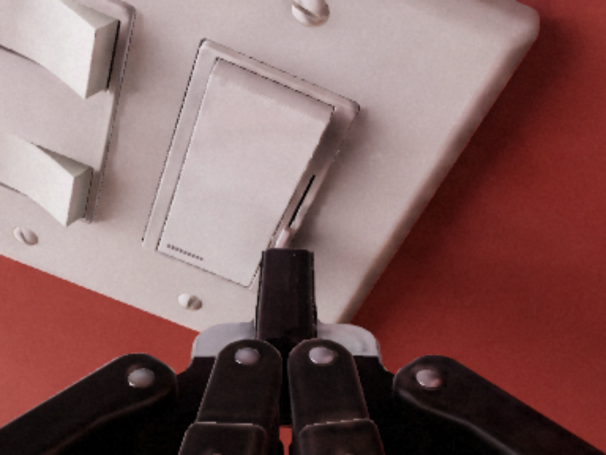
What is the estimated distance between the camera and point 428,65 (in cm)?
15.2

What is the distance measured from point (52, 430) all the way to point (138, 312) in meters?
0.11

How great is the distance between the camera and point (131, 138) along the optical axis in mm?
182

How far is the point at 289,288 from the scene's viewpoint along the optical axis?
0.17m

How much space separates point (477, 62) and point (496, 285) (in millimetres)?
67

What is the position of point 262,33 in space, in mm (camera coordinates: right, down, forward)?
(-7, -36, 155)

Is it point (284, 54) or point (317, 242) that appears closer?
point (284, 54)

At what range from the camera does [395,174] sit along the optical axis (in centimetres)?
17.2

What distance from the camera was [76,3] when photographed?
159 mm

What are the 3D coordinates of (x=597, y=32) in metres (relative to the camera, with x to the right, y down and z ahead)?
(0.052, -0.035, 0.148)

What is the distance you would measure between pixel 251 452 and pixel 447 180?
0.08 m

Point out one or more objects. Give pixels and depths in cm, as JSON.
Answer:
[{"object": "light switch", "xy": [56, 26], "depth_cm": 16.2}]

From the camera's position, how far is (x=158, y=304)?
222 mm

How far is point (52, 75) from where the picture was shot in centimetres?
17.2

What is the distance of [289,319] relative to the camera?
0.16 meters

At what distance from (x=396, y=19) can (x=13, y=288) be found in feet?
0.50

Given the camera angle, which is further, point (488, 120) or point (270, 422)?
point (488, 120)

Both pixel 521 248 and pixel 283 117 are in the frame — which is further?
pixel 521 248
